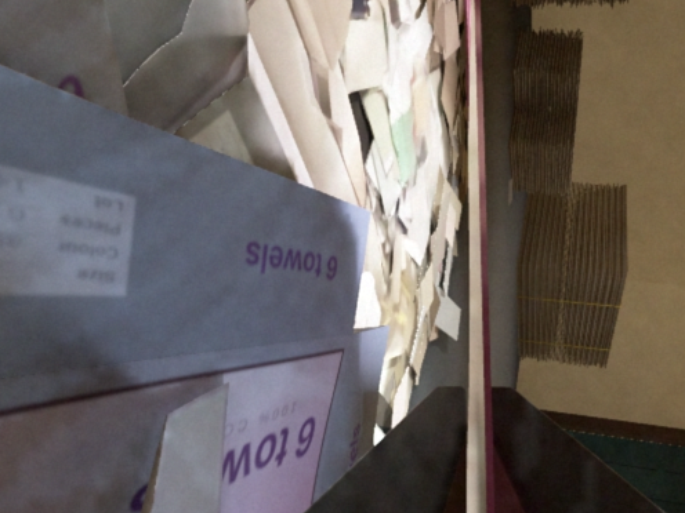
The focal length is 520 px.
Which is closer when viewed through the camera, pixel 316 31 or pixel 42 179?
pixel 42 179

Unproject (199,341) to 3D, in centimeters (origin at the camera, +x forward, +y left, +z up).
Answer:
(21.3, 5.0, -3.2)

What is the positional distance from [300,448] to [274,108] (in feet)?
0.638

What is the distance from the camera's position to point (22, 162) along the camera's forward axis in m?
0.156

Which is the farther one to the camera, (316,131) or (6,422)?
(316,131)

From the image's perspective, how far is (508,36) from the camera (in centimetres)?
152.0

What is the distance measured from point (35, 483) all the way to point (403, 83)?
0.578 metres

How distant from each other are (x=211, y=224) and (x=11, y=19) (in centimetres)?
8.1

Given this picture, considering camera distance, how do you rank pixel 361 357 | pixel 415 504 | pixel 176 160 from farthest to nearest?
pixel 361 357 → pixel 176 160 → pixel 415 504

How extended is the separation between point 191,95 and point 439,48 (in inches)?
24.55

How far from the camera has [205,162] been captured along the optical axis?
0.693ft

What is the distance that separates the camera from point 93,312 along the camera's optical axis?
175mm

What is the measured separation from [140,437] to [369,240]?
411mm

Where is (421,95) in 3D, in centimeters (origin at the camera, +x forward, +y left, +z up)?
(71.4, -11.7, 22.2)

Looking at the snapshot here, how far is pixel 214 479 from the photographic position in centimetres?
22.8

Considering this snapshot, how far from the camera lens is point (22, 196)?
0.156m

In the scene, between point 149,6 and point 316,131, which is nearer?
point 149,6

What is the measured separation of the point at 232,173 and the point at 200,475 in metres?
0.120

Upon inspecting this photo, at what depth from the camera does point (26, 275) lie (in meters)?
0.157

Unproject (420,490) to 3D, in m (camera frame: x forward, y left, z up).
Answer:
(0.041, -0.007, -0.019)

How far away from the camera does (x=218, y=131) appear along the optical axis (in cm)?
26.6

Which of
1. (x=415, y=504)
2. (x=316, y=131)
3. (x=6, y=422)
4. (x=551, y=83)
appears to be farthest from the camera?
(x=551, y=83)

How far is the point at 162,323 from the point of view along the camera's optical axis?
0.198 m
